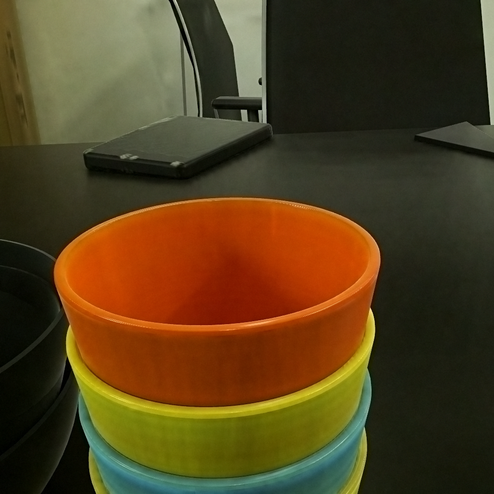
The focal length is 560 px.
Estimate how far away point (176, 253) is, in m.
0.173
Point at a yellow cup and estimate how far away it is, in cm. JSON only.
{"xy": [172, 437], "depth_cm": 11.5}
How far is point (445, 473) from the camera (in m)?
0.252
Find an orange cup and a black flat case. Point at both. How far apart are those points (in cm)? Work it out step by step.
Orange cup: pixel (206, 301), depth ≈ 18.0 cm
Black flat case: pixel (201, 150), depth ≈ 76.6 cm
Offset across the image ≈ 15.7 cm
Depth offset = 76.6 − 18.0 = 58.6 cm
Distance = √(offset across the image² + depth offset²) = √(15.7² + 58.6²) = 60.7 cm
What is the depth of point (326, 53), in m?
1.152
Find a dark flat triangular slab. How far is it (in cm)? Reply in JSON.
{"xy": [454, 133], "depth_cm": 87.1}
